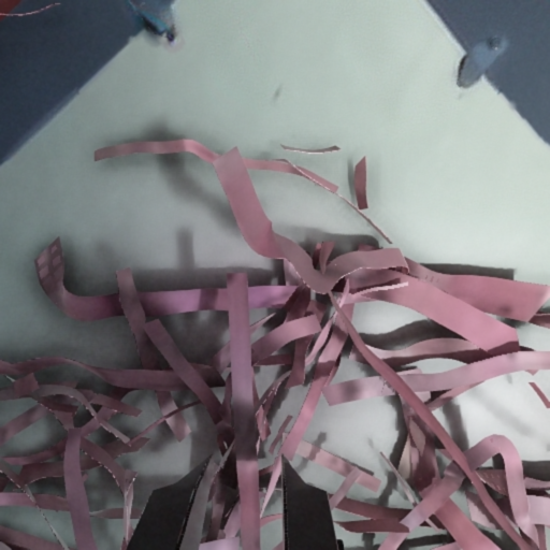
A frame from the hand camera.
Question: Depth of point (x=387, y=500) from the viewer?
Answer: It's roughly 20.6 centimeters from the lens.

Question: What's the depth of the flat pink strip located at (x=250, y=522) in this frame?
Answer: About 16.6 centimeters.

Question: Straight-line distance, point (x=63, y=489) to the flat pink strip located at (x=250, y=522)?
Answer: It's about 9.6 centimeters.

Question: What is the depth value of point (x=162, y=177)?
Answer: Its depth is about 19.3 centimeters.

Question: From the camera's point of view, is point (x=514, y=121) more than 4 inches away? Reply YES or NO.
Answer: YES

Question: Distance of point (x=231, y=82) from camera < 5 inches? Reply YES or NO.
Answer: NO

